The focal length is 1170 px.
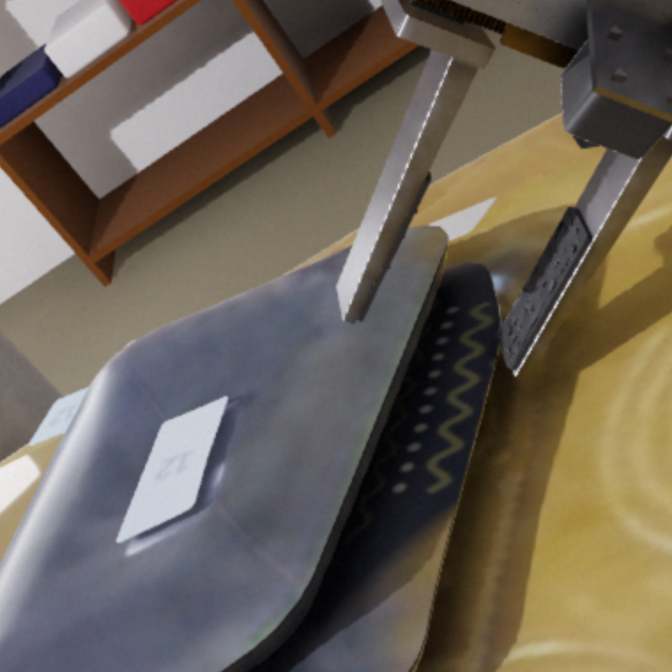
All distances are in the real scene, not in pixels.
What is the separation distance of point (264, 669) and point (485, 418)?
0.386 ft

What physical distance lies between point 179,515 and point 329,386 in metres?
0.064

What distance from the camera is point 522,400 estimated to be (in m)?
0.393

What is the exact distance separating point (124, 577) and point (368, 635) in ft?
0.283

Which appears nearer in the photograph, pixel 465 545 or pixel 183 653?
pixel 183 653

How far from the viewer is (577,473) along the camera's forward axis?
0.353 metres

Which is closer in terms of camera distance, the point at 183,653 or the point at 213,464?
the point at 183,653

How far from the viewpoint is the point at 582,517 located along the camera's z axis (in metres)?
0.338

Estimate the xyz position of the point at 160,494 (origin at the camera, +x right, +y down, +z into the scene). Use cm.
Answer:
(-5.8, 5.2, 38.0)

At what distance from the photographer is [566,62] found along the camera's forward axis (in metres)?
0.322

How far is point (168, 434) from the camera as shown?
16.08 inches

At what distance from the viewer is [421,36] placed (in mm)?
313

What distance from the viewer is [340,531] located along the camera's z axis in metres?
0.347

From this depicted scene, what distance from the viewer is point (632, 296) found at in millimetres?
401

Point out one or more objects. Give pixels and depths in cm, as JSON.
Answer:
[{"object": "bagged garment", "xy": [87, 655], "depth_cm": 34.4}]

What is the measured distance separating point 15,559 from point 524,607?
0.190 metres

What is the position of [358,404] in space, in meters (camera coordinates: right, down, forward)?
(0.007, 0.022, 0.370)

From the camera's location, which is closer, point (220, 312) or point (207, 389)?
point (207, 389)
